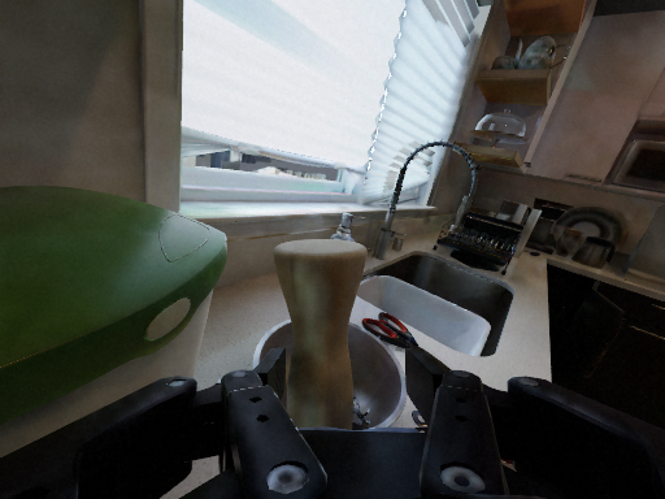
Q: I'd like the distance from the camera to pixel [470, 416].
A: 56 mm
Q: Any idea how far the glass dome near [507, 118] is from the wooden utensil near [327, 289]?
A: 1705 mm
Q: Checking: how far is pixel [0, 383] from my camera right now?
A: 108 mm
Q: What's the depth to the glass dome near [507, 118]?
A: 1377 mm
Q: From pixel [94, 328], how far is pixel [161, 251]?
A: 89 mm
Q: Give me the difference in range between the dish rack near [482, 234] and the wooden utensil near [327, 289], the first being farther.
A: 1371 mm
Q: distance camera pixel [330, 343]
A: 125 mm
